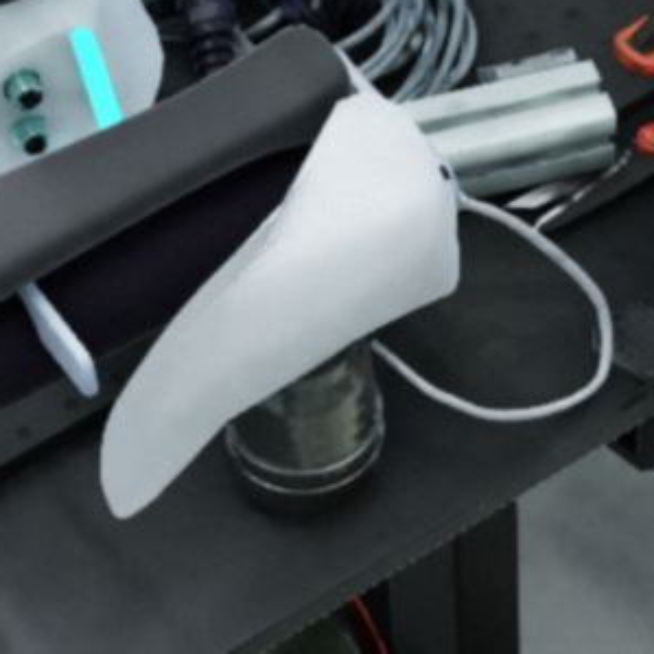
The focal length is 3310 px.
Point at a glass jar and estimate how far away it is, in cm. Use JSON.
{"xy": [316, 456], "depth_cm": 143.5}
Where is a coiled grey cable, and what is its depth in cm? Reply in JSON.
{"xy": [399, 12], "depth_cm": 163.4}
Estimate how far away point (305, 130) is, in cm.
141.2
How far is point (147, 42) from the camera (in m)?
1.553
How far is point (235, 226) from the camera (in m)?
1.419
